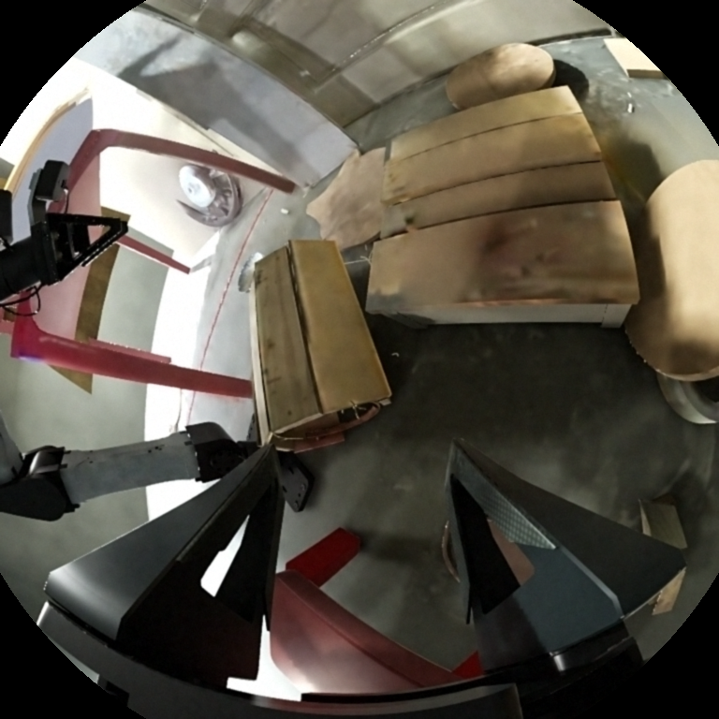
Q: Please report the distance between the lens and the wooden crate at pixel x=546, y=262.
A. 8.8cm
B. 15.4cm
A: B
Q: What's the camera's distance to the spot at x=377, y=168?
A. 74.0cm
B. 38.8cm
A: B
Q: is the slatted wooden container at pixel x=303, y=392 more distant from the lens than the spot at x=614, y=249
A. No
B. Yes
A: B
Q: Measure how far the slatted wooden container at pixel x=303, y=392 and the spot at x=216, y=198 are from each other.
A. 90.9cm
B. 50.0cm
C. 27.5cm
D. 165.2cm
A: A
